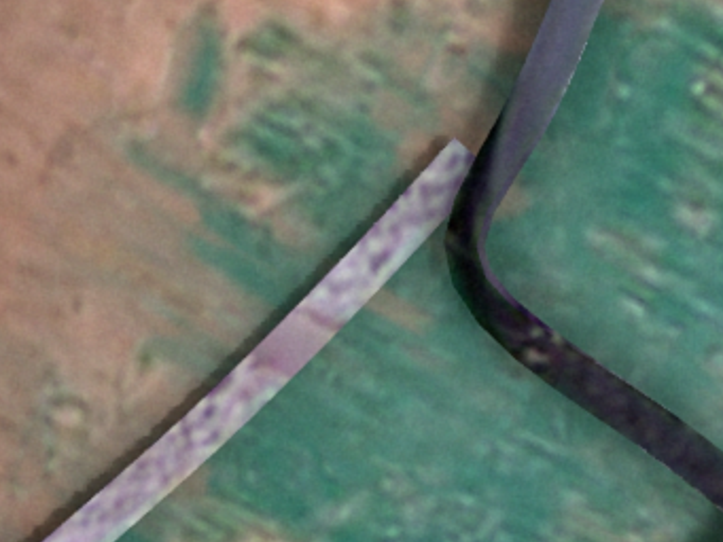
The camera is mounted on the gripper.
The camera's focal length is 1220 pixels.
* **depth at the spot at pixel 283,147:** 22 cm
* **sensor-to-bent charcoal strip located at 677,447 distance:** 23 cm
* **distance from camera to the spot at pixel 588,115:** 22 cm
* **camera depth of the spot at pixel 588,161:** 22 cm
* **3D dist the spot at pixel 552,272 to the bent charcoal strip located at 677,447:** 4 cm
